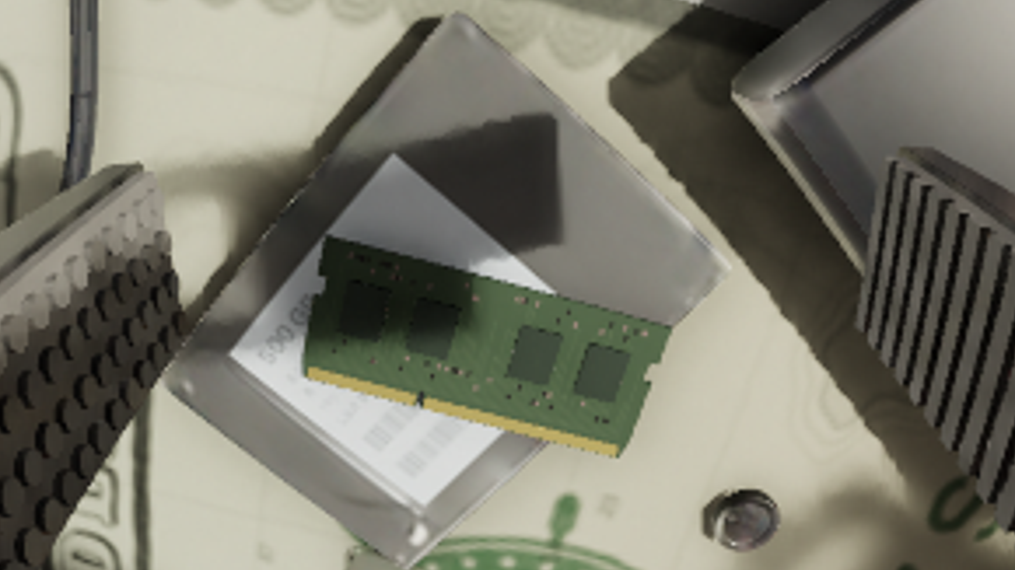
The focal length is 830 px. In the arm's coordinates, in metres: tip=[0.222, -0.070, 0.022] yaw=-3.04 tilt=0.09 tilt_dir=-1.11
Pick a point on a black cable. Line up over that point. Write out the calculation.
Black cable: pixel (85, 43)
Going straight down, the gripper lands at: (526, 146)
Gap right in the picture ~ -0.087 m
Gap up in the picture ~ 0.026 m
Picture right, in the arm's axes = (cos(yaw), sin(yaw)) = (cos(-3.04), sin(-3.04)) = (-0.995, -0.101)
Picture up, in the arm's axes = (-sin(yaw), cos(yaw)) = (0.101, -0.995)
Move = gap right * picture right + gap up * picture up = -0.087 * (-0.995, -0.101) + 0.026 * (0.101, -0.995) = (0.089, -0.017) m
Target = tip + move = (0.222, -0.070) + (0.089, -0.017) = (0.311, -0.087) m
Length of the move = sqrt(0.089**2 + (-0.017)**2) = 0.091 m
Lined up before moving (within 0.02 m)? 0.091 >= 0.02, so no
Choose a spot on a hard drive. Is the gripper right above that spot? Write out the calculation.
Hard drive: pixel (540, 208)
Going straight down, the gripper lands at: (526, 146)
Gap right in the picture ~ 0.002 m
Gap up in the picture ~ -0.011 m
Picture right, in the arm's axes = (cos(yaw), sin(yaw)) = (cos(-3.04), sin(-3.04)) = (-0.995, -0.101)
Picture up, in the arm's axes = (-sin(yaw), cos(yaw)) = (0.101, -0.995)
Move = gap right * picture right + gap up * picture up = 0.002 * (-0.995, -0.101) + (-0.011) * (0.101, -0.995) = (-0.003, 0.011) m
Target = tip + move = (0.222, -0.070) + (-0.003, 0.011) = (0.219, -0.059) m
Length of the move = sqrt((-0.003)**2 + 0.011**2) = 0.011 m
Lined up (within 0.02 m)? 0.011 < 0.02, so yes
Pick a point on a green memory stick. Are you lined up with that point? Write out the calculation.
Green memory stick: pixel (547, 365)
Going straight down, the gripper lands at: (526, 146)
Gap right in the picture ~ 0.003 m
Gap up in the picture ~ -0.041 m
Picture right, in the arm's axes = (cos(yaw), sin(yaw)) = (cos(-3.04), sin(-3.04)) = (-0.995, -0.101)
Picture up, in the arm's axes = (-sin(yaw), cos(yaw)) = (0.101, -0.995)
Move = gap right * picture right + gap up * picture up = 0.003 * (-0.995, -0.101) + (-0.041) * (0.101, -0.995) = (-0.007, 0.040) m
Target = tip + move = (0.222, -0.070) + (-0.007, 0.040) = (0.215, -0.030) m
Length of the move = sqrt((-0.007)**2 + 0.040**2) = 0.041 m
Lined up (within 0.02 m)? 0.041 >= 0.02, so no
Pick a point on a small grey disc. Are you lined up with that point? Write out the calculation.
Small grey disc: pixel (750, 526)
Going straight down, the gripper lands at: (526, 146)
Gap right in the picture ~ 0.050 m
Gap up in the picture ~ -0.087 m
Picture right, in the arm's axes = (cos(yaw), sin(yaw)) = (cos(-3.04), sin(-3.04)) = (-0.995, -0.101)
Picture up, in the arm's axes = (-sin(yaw), cos(yaw)) = (0.101, -0.995)
Move = gap right * picture right + gap up * picture up = 0.050 * (-0.995, -0.101) + (-0.087) * (0.101, -0.995) = (-0.059, 0.082) m
Target = tip + move = (0.222, -0.070) + (-0.059, 0.082) = (0.163, 0.012) m
Length of the move = sqrt((-0.059)**2 + 0.082**2) = 0.101 m
Lined up (within 0.02 m)? 0.101 >= 0.02, so no
